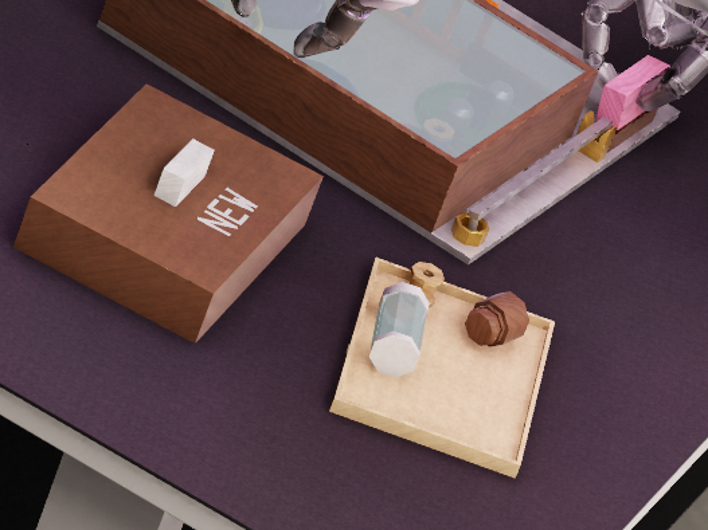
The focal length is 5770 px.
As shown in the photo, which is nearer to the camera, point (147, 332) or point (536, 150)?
point (147, 332)

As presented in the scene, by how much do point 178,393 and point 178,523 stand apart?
121 mm

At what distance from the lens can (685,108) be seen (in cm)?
403.8

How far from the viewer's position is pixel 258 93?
12.579 feet

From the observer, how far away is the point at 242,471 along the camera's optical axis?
3.537m

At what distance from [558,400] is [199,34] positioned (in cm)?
36.3

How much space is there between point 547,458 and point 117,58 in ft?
1.441

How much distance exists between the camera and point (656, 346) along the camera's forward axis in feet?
12.427

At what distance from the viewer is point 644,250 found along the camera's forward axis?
3.876 meters

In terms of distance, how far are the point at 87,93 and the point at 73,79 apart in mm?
16

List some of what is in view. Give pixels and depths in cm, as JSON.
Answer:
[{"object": "jar", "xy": [395, 305], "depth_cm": 367.2}, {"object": "stopper", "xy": [482, 328], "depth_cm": 370.3}, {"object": "pink block", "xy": [621, 109], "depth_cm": 393.0}]

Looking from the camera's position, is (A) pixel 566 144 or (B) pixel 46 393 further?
(A) pixel 566 144

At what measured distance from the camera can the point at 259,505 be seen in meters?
3.516

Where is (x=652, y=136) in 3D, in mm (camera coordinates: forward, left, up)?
(3994, -206, 89)

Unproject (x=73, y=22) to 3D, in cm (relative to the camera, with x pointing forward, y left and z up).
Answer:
(388.2, 18.9, 16.4)

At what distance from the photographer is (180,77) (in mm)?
3864

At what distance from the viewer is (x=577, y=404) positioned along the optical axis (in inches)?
145.92

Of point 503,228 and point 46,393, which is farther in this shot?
point 503,228
